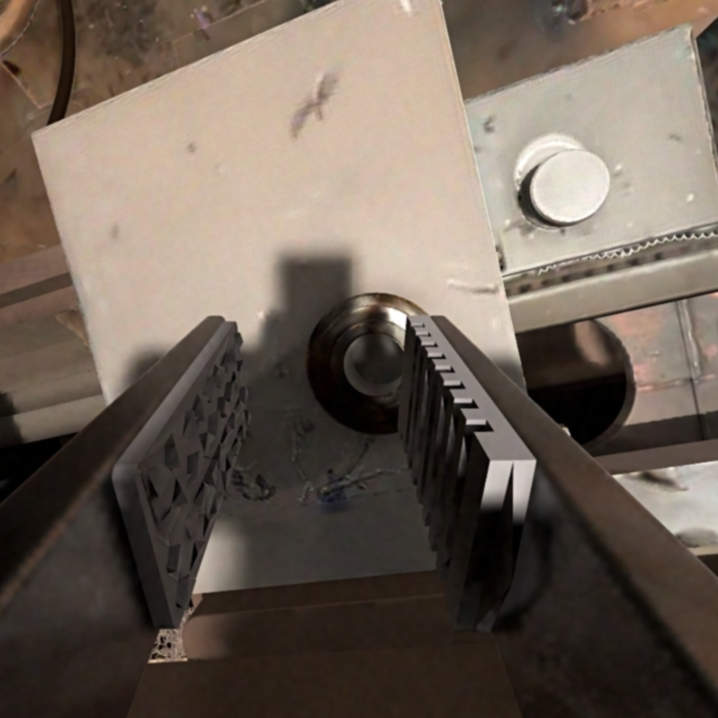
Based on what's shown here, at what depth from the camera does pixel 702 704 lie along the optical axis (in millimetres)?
19

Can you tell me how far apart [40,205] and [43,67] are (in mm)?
373

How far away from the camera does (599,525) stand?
0.027 metres

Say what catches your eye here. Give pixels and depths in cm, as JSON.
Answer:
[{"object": "dark ring bearing", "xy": [336, 379], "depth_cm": 13.2}]

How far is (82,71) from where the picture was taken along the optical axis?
94.9 cm

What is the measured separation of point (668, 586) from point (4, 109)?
159.9 centimetres

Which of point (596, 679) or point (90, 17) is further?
point (90, 17)

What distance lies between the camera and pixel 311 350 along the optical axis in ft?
0.433

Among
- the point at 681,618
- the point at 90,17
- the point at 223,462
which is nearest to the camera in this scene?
the point at 681,618

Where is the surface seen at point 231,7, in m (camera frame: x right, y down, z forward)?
(-0.319, -0.869, 0.878)

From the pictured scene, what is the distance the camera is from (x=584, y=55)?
0.801 meters

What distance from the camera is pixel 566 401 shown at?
48.6cm

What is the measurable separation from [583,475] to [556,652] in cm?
1.4

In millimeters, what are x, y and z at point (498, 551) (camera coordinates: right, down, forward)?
(13, 18, 36)

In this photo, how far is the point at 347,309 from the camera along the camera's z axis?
0.129m

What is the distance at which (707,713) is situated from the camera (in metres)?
0.019

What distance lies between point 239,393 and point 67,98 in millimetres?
1377

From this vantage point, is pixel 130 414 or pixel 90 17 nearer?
pixel 130 414
